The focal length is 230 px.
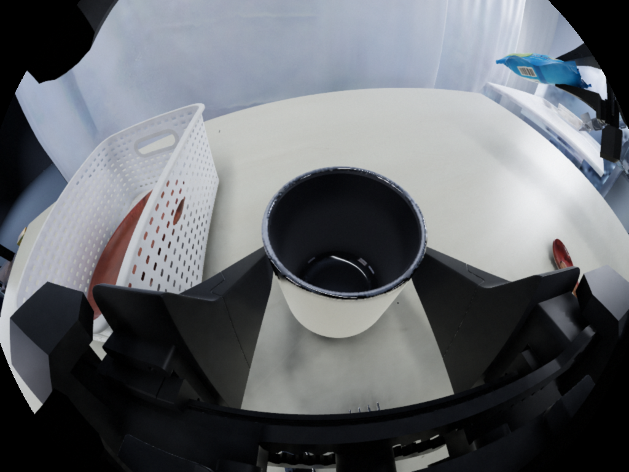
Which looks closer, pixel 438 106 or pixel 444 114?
pixel 444 114

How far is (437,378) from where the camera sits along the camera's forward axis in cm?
11.9

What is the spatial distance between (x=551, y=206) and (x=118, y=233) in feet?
1.902

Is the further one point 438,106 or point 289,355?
point 438,106

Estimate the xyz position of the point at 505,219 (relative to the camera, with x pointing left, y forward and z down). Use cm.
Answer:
(-22.2, 20.0, -2.0)

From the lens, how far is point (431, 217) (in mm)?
202

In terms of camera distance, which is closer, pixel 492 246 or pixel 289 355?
pixel 289 355

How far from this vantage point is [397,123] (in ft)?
1.053

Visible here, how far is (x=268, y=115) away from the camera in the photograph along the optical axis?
34.2 cm

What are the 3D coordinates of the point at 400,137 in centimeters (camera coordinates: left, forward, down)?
(-12.4, 29.1, -14.0)

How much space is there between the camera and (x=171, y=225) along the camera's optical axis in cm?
12.2

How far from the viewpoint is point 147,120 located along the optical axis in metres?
0.175

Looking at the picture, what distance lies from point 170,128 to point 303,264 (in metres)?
0.200

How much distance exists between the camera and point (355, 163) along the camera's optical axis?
0.830 ft

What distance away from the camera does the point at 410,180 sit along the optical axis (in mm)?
234

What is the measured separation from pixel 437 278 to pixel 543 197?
349 mm

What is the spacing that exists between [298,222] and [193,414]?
0.336 ft
